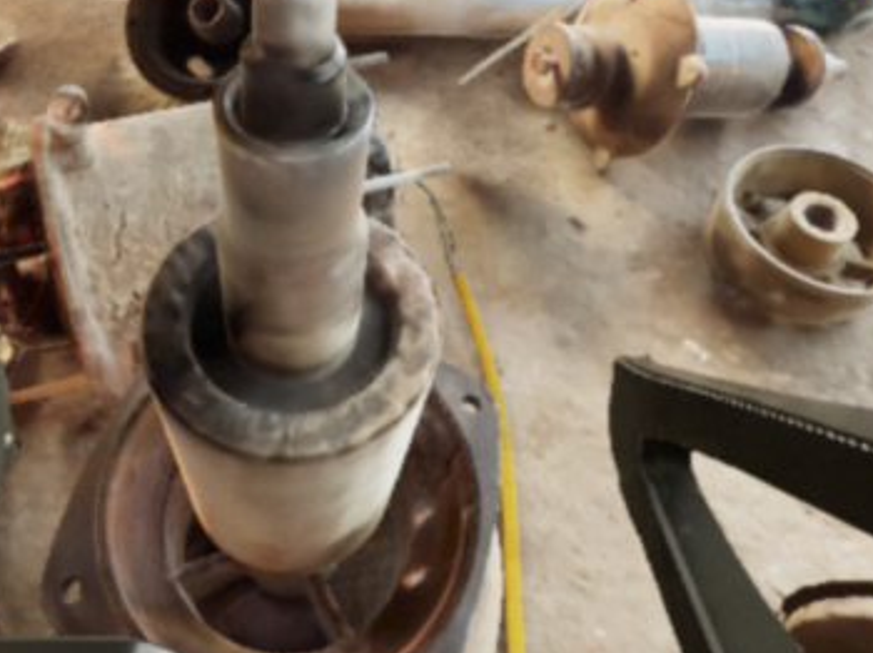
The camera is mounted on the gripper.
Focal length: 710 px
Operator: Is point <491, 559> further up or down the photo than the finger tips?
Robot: down
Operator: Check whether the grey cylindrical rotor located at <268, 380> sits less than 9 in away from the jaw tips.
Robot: yes
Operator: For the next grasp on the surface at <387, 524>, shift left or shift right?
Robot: right
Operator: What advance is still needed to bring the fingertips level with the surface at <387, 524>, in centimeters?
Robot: 31.6 cm
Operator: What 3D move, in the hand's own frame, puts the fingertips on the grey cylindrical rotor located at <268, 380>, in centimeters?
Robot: 2.0 cm left, 6.1 cm down, 11.1 cm forward
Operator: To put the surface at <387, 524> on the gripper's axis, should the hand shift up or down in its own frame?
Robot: down
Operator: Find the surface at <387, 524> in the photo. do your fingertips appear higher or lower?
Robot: higher
